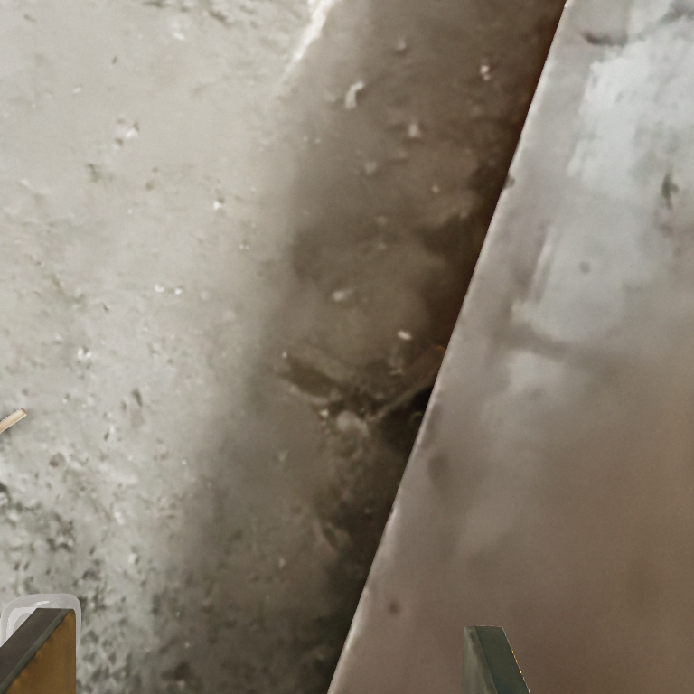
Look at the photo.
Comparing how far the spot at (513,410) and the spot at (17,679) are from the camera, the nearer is the spot at (17,679).
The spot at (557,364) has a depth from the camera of 0.570 metres.
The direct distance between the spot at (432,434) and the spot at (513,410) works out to 0.059 metres.
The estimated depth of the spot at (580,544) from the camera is 0.537 metres.
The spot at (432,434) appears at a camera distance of 0.559 metres.
